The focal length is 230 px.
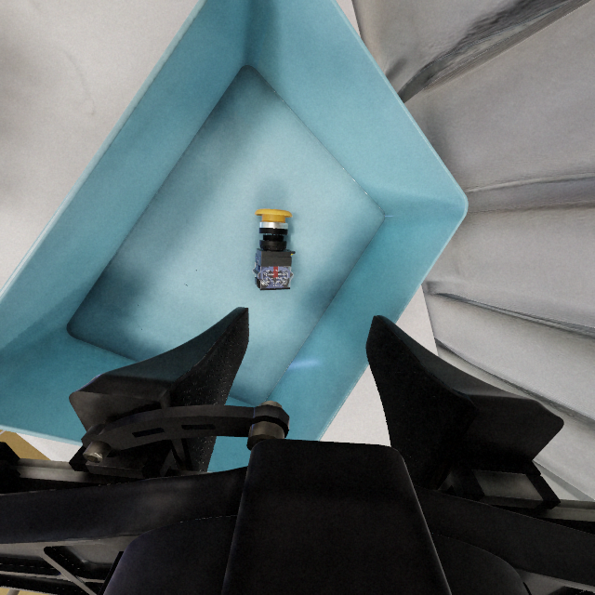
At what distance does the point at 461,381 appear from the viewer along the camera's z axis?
0.223 feet

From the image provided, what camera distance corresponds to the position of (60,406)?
0.510 ft

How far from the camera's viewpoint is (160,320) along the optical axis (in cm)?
23.6

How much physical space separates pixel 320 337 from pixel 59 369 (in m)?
0.23

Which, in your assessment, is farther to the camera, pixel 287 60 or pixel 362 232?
pixel 362 232

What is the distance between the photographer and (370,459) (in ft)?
0.10

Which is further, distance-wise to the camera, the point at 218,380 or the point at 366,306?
the point at 366,306

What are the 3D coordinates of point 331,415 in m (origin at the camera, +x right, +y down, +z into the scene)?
(0.031, 0.108, 0.216)

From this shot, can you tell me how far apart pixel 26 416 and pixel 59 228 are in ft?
0.37

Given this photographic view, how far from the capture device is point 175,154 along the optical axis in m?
0.20

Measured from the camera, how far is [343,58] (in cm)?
16.6

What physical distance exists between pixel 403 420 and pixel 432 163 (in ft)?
0.69

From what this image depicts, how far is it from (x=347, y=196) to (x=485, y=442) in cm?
27.1

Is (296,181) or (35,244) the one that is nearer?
(35,244)

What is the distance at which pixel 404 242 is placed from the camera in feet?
0.84

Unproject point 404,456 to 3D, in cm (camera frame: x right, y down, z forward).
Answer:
(3.7, 5.5, 8.1)

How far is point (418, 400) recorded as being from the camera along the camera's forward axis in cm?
7.5

